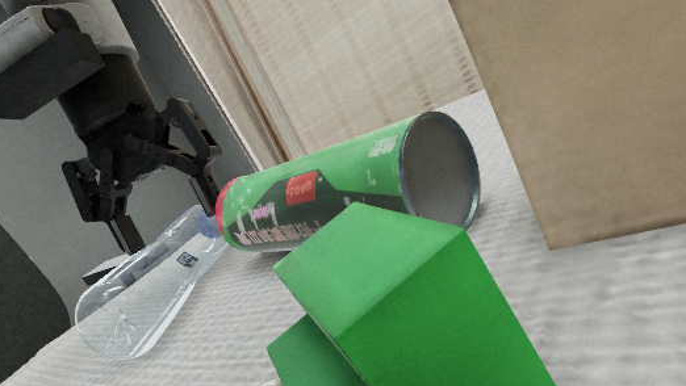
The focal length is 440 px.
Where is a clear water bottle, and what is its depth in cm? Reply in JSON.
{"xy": [145, 311], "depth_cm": 28.7}
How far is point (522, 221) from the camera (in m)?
0.216
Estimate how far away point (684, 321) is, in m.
0.123
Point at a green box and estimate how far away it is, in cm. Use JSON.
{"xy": [446, 382], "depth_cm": 10.0}
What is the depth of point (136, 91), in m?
0.376
